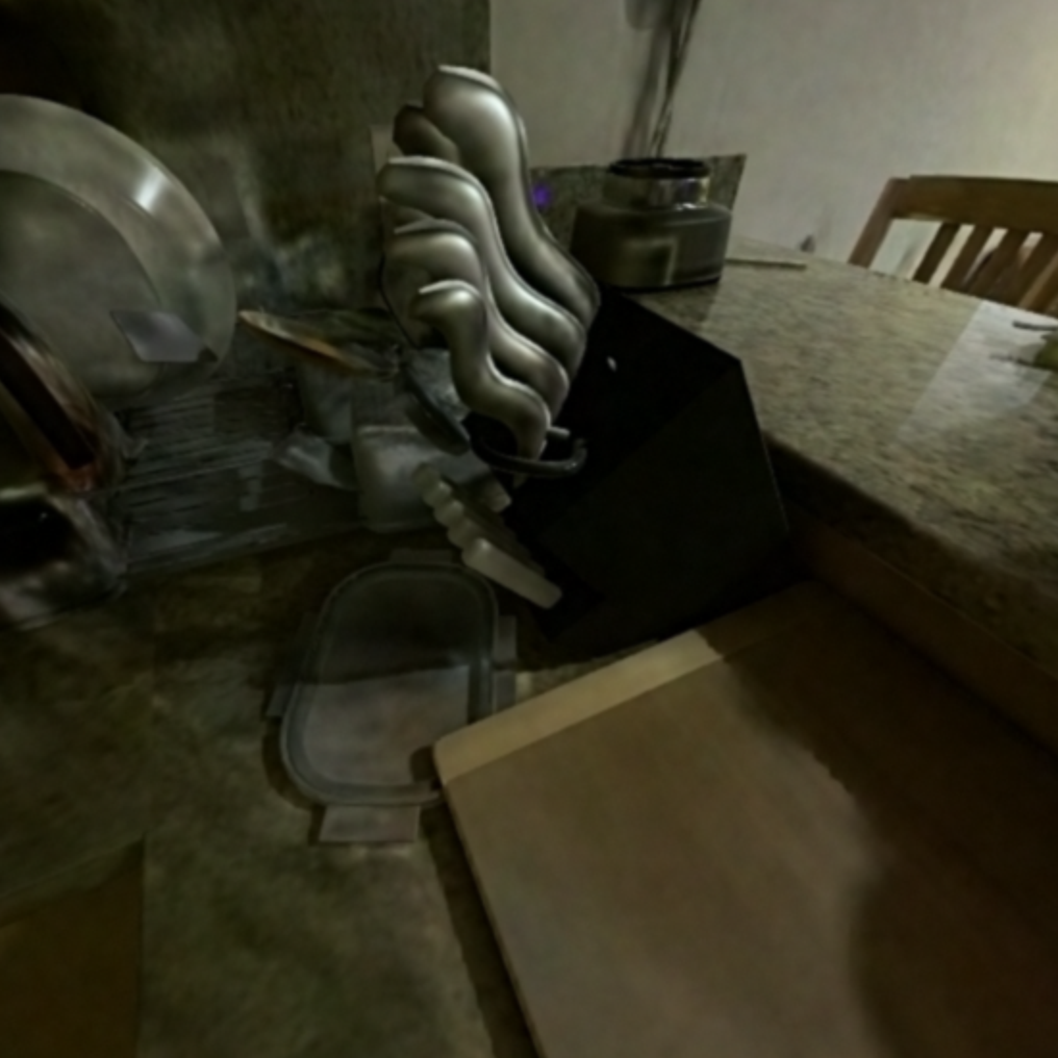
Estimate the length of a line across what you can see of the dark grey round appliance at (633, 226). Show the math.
Actual size: about 19.1 cm
Edge pixels: (573, 226), (730, 226)
Size in the image = 730 - 573 = 157 px
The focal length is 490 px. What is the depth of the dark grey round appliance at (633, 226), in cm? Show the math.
Distance from the camera = focal length * actual size / size in the image = 490 * 19.1 / 157 = 59.6 cm
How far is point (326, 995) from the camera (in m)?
0.228
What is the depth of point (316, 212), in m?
0.605
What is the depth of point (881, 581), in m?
0.351
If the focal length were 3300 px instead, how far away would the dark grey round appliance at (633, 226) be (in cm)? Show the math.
Distance from the camera = focal length * actual size / size in the image = 3300 * 19.1 / 157 = 401.5 cm
